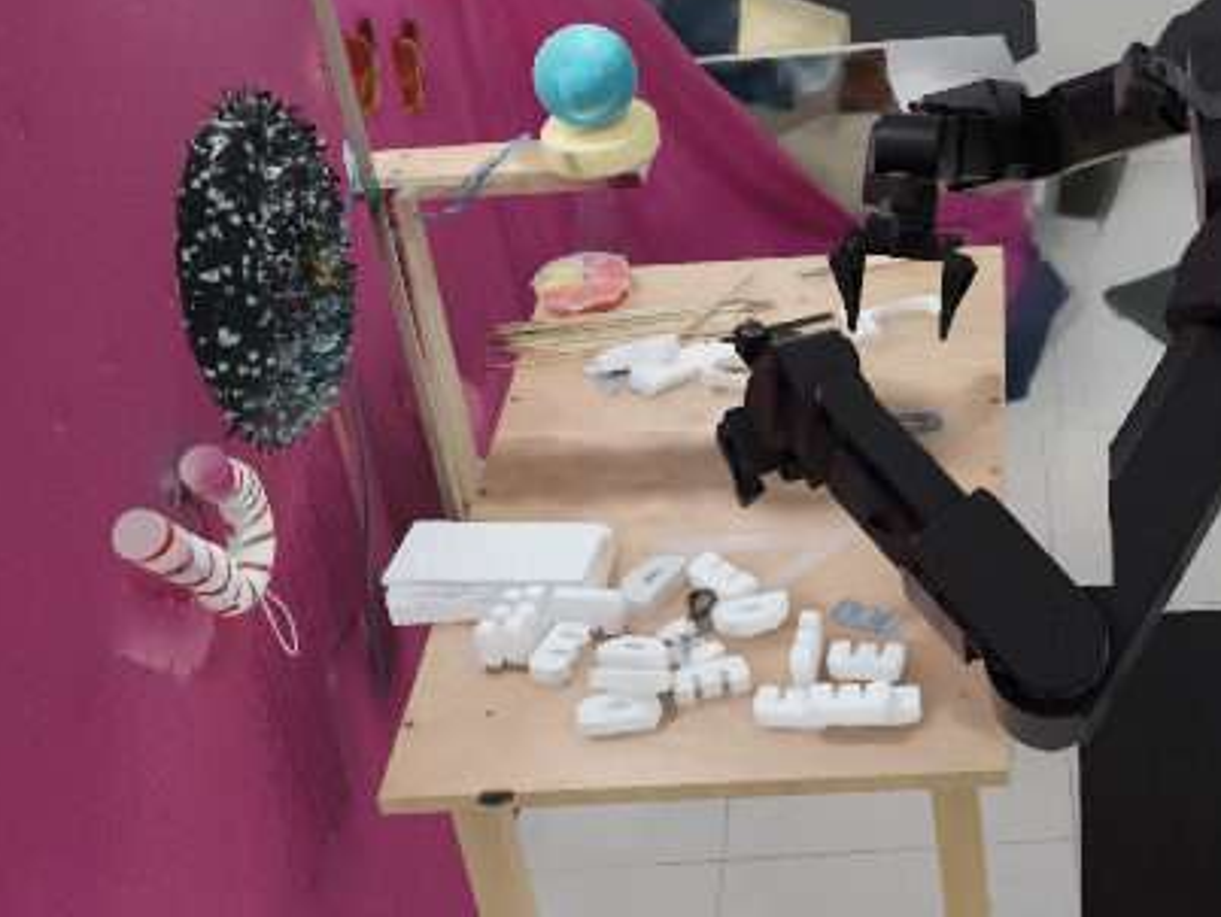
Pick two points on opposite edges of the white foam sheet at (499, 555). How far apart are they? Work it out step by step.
True size: about 19.1 cm
Endpoints: (394, 555), (598, 555)
Apparent size = 598 - 394 = 204 px
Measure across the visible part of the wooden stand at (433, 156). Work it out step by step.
True size: about 13.3 cm
Endpoints: (355, 175), (495, 142)
Apparent size = sqrt((495 - 355)^2 + (175 - 142)^2) = 144 px
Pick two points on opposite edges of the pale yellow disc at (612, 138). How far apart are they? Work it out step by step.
True size: about 10.2 cm
Endpoints: (544, 155), (658, 128)
Apparent size = sqrt((658 - 544)^2 + (155 - 128)^2) = 117 px
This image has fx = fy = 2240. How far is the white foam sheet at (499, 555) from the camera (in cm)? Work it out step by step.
Depth = focal length * true size / apparent size = 2240 * 19.1 / 204 = 209.7 cm
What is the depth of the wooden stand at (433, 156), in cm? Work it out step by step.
Depth = focal length * true size / apparent size = 2240 * 13.3 / 144 = 206.9 cm
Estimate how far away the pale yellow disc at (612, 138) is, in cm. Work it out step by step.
Depth = focal length * true size / apparent size = 2240 * 10.2 / 117 = 195.3 cm
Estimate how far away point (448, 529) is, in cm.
206.7
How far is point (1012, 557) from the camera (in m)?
1.63
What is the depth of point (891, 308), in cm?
238.9
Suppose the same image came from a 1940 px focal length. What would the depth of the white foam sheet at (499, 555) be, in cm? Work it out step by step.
Depth = focal length * true size / apparent size = 1940 * 19.1 / 204 = 181.6 cm
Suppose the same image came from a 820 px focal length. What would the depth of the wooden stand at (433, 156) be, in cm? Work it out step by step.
Depth = focal length * true size / apparent size = 820 * 13.3 / 144 = 75.7 cm
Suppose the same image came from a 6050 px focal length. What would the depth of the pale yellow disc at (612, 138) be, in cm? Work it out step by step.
Depth = focal length * true size / apparent size = 6050 * 10.2 / 117 = 527.4 cm
